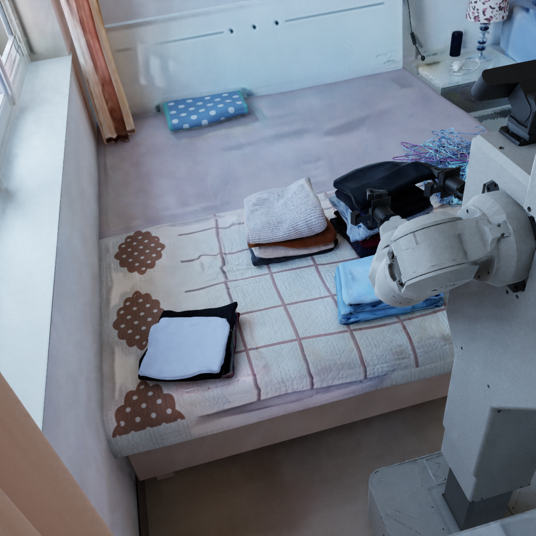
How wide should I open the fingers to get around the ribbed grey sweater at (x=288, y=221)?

Roughly 0.28 m.

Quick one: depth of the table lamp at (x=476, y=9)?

Roughly 3.16 m.

